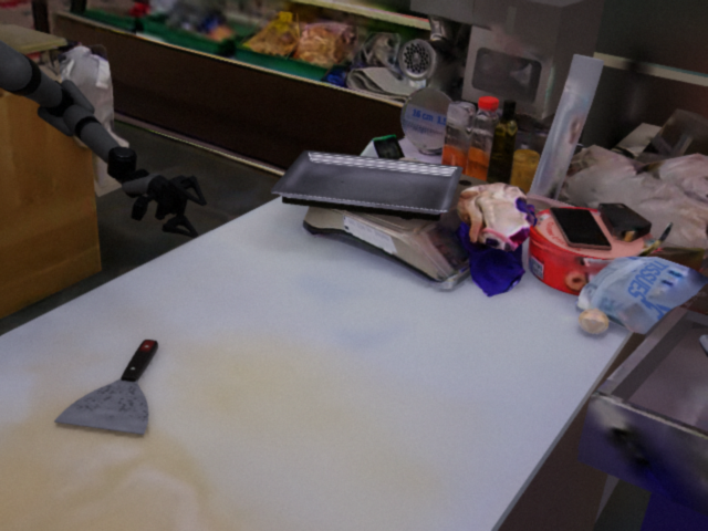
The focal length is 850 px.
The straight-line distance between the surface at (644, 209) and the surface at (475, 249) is 0.47m.
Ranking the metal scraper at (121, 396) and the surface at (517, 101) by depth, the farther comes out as the surface at (517, 101).
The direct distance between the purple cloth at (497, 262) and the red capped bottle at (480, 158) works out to 0.44m.
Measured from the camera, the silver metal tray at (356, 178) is 1.73m away.
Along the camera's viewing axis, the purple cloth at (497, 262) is 1.58m out.
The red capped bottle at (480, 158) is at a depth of 1.95m.
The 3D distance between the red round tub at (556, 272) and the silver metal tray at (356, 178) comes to 0.45m.
